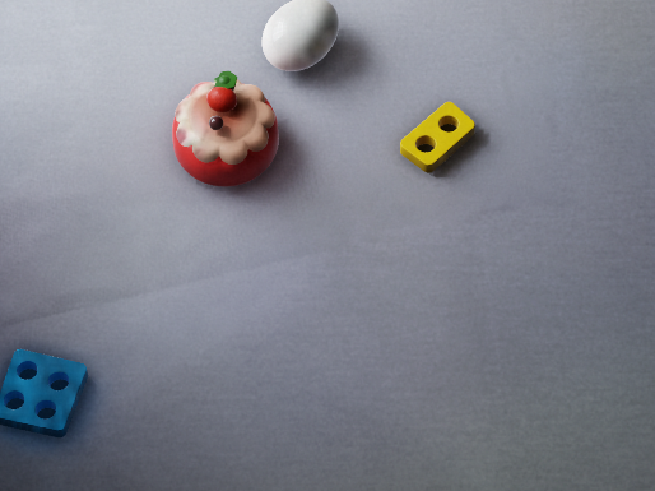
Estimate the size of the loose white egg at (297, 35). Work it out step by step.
Physical span ≈ 5.3 cm
Edges: (270, 63), (330, 3)
Span in the image = √((330 − 270)² + (63 − 3)²) = 85 px
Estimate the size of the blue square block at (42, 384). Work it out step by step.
Physical span ≈ 4.7 cm
Edges: (31, 432), (50, 355)
Span in the image = √((50 − 31)² + (432 − 355)²) = 79 px
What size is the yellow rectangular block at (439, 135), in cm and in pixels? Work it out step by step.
Physical span ≈ 4.6 cm
Edges: (410, 161), (465, 113)
Span in the image = √((465 − 410)² + (161 − 113)²) = 73 px
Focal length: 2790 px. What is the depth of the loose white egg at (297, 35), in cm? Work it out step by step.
Depth = focal length × physical span / span in the image = 2790 × 5.3 / 85 = 174.0 cm
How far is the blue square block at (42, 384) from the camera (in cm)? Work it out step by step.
Depth = focal length × physical span / span in the image = 2790 × 4.7 / 79 = 166.0 cm
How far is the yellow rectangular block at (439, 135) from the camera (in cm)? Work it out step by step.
Depth = focal length × physical span / span in the image = 2790 × 4.6 / 73 = 175.8 cm
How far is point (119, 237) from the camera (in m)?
1.674
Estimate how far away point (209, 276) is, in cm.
165.7
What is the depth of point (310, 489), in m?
1.579
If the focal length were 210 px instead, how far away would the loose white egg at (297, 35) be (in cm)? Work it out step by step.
Depth = focal length × physical span / span in the image = 210 × 5.3 / 85 = 13.1 cm
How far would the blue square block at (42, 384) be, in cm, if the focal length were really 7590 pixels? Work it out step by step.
Depth = focal length × physical span / span in the image = 7590 × 4.7 / 79 = 451.6 cm
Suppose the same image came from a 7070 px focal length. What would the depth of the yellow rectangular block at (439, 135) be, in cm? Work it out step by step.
Depth = focal length × physical span / span in the image = 7070 × 4.6 / 73 = 445.5 cm
